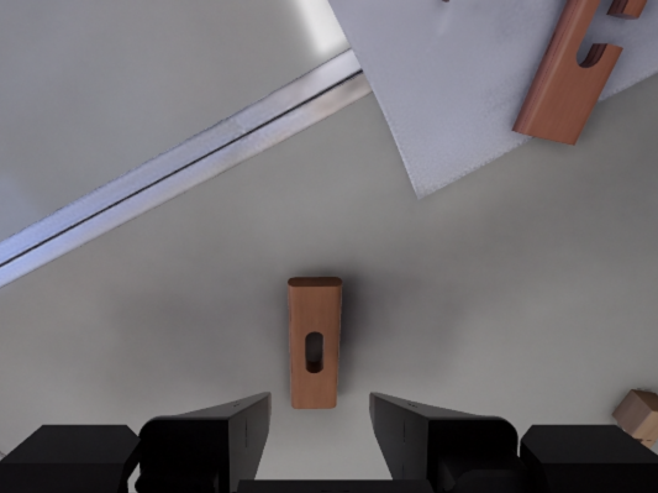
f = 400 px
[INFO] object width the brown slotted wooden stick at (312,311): 28 mm
